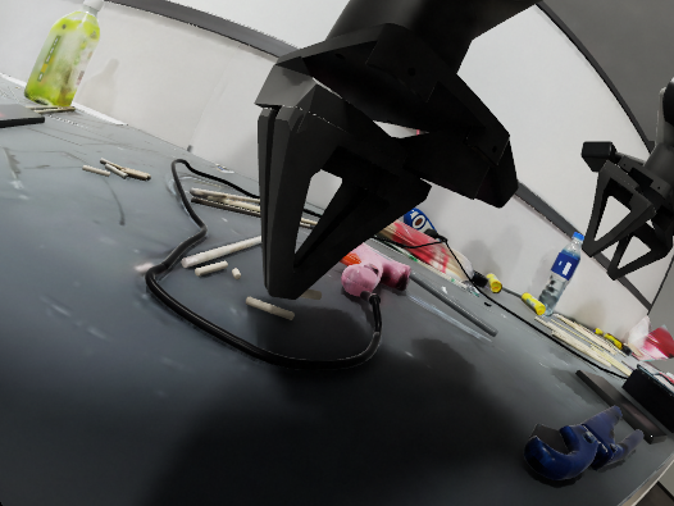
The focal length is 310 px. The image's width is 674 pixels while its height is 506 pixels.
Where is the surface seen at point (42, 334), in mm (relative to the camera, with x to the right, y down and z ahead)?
(-103, 30, 71)

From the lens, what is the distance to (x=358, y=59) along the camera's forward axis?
0.265 ft

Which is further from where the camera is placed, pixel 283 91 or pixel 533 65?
pixel 533 65

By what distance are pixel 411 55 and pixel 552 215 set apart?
86.6 centimetres

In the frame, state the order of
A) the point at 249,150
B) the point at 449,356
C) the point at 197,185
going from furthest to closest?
1. the point at 249,150
2. the point at 197,185
3. the point at 449,356

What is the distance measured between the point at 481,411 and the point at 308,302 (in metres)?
0.130

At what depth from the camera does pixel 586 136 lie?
2.126 feet

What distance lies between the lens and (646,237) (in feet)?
0.719

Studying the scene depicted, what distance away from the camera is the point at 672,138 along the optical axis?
6.13 inches

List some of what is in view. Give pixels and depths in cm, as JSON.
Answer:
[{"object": "black box", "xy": [656, 396], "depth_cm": 24.4}, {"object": "green plastic bottle", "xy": [77, 45], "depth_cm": 29.2}, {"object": "pink glue gun", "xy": [397, 274], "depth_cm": 30.2}, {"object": "blue pipe cutter", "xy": [596, 441], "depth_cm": 12.0}, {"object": "black glue gun cord", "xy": [171, 259], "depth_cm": 15.7}]

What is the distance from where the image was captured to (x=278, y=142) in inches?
3.86

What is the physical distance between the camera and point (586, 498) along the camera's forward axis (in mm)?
89

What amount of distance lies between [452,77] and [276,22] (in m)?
0.588

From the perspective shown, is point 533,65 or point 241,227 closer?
point 241,227

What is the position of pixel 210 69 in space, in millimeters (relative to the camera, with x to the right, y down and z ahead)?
(-251, -346, 490)

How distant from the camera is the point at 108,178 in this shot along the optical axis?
0.219m

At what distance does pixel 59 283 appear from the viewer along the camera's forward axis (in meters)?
0.095

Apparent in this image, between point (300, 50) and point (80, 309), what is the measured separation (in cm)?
13.6
